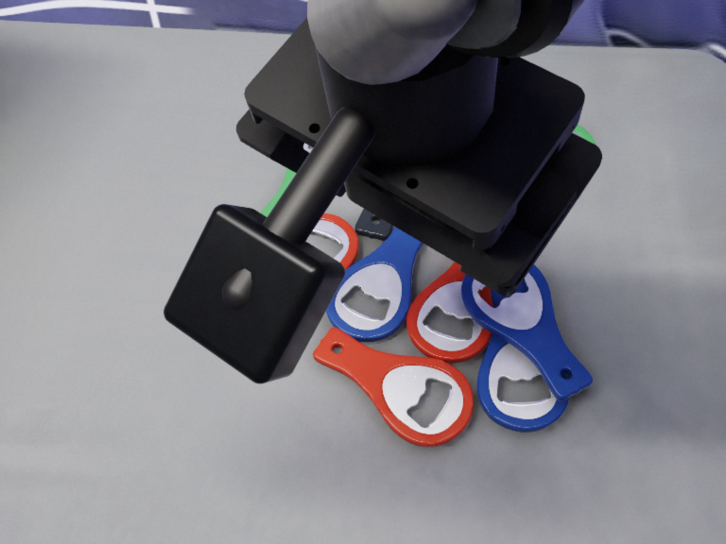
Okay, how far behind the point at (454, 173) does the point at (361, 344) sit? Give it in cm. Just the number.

19.0

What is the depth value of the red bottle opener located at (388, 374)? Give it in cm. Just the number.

43.6

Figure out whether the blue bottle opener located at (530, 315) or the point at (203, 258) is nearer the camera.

point at (203, 258)

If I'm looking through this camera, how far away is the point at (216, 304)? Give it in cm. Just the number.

23.7

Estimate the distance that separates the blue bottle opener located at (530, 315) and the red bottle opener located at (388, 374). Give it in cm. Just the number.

8.7

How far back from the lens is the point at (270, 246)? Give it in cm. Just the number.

23.1

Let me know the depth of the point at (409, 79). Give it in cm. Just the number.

21.7

